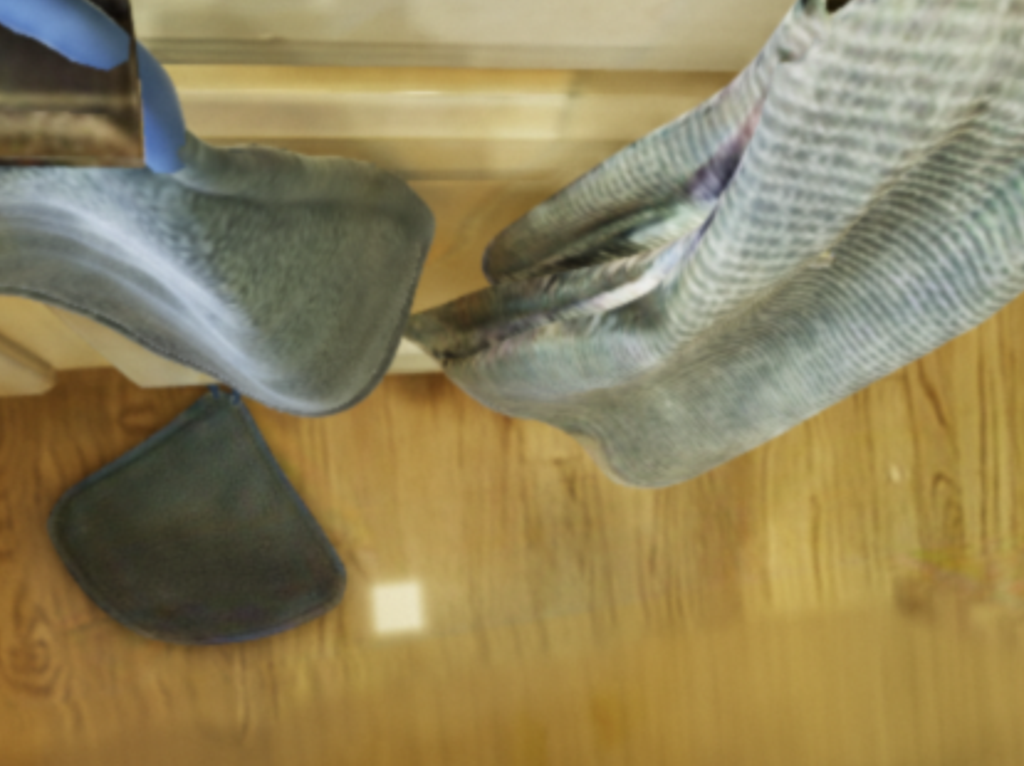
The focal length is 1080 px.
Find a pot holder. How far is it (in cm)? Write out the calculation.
Pixel: (243, 530)
Endpoints: (97, 605), (291, 485)
Apparent size = √((291 − 97)² + (605 − 485)²) = 228 px
Real size ≈ 18.6 cm
Distance = focal length × real size / apparent size = 1080 × 18.6 / 228 = 88.1 cm
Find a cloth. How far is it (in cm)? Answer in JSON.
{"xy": [300, 315], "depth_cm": 27.4}
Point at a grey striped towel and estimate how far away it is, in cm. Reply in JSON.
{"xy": [975, 107], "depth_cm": 18.7}
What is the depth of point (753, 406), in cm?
36.1
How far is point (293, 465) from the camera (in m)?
0.936
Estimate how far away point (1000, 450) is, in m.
1.119
